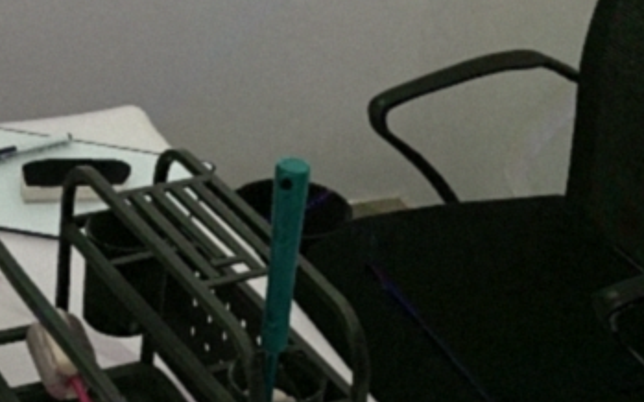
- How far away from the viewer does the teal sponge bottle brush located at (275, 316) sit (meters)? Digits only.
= 1.21
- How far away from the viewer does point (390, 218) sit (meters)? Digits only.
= 2.44
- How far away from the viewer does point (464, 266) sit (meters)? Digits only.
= 2.33
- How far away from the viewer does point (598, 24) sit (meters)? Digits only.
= 2.33
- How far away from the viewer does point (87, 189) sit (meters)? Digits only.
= 1.84
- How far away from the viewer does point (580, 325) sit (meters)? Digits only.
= 2.23
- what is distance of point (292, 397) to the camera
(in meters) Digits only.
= 1.26
